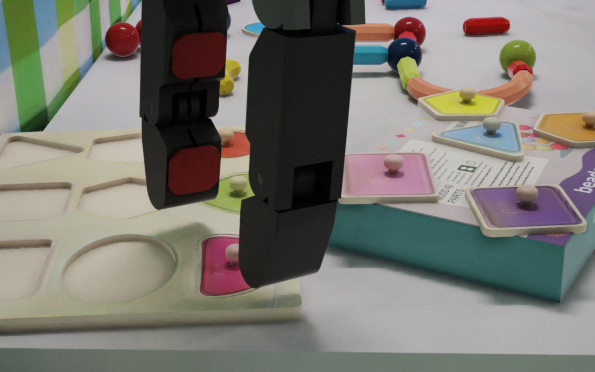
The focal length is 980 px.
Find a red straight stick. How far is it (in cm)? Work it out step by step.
Position in the image: (474, 29)
Edge pixels: (462, 27), (509, 24)
Size in the image = sqrt((509 - 462)**2 + (27 - 24)**2) = 47 px
Physical size ~ 5.3 cm
Depth = focal length * physical size / size in the image = 980 * 5.3 / 47 = 110.5 cm
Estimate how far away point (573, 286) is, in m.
0.580
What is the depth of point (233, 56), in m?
1.031
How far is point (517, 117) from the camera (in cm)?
74.4
